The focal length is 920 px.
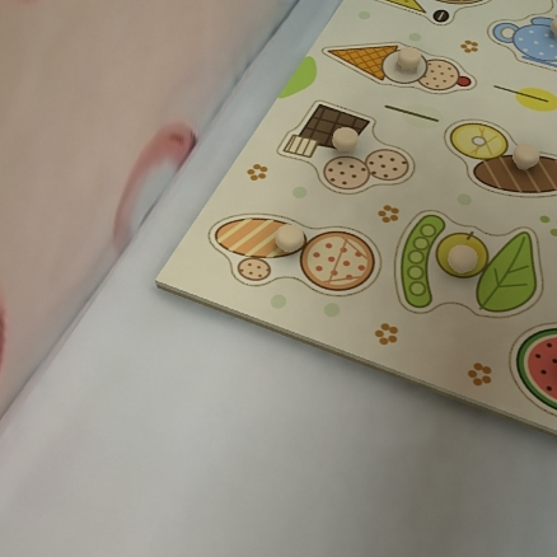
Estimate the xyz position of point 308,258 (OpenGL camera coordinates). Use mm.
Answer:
(12, 8, -382)

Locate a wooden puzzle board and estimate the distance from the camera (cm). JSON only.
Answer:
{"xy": [480, 365], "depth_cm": 35.1}

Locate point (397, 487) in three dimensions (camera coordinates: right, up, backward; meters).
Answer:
(0.042, -0.074, -0.326)

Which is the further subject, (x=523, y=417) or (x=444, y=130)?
(x=444, y=130)

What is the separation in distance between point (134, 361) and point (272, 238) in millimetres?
79

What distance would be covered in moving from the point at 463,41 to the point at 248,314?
0.203m

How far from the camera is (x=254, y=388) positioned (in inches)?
13.77

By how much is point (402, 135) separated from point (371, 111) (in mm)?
21

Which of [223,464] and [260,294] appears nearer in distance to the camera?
[223,464]

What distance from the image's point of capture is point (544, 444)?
1.106ft

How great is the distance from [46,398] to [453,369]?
154mm

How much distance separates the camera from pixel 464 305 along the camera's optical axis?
0.368 meters

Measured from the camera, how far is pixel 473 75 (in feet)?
1.493

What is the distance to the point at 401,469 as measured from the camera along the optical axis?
330 mm

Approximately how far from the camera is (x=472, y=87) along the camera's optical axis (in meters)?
0.450

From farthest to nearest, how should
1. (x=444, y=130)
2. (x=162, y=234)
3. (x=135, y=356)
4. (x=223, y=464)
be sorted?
(x=444, y=130)
(x=162, y=234)
(x=135, y=356)
(x=223, y=464)

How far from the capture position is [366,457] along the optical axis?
33.3 cm

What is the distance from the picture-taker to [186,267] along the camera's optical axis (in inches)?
14.88
